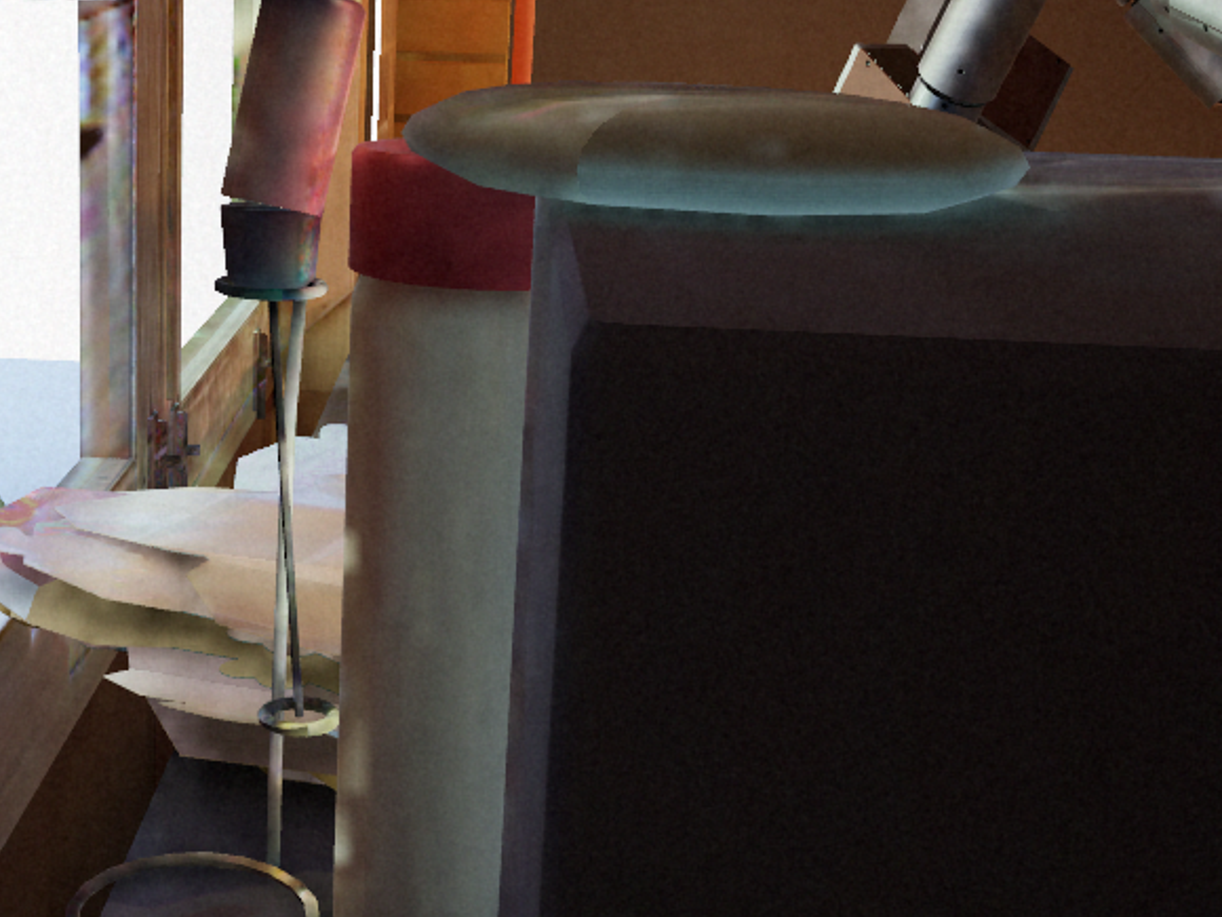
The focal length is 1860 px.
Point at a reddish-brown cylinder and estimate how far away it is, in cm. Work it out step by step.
Location: (283, 95)
Opposite edges: (234, 124), (339, 144)
Span in pixels = √((339 − 234)² + (144 − 124)²) = 107 px
Physical span ≈ 2.8 cm
Distance = focal length × physical span ÷ span in pixels = 1860 × 2.8 ÷ 107 = 48.7 cm
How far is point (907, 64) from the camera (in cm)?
124.3
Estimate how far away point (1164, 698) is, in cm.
18.8
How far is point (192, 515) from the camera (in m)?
0.807
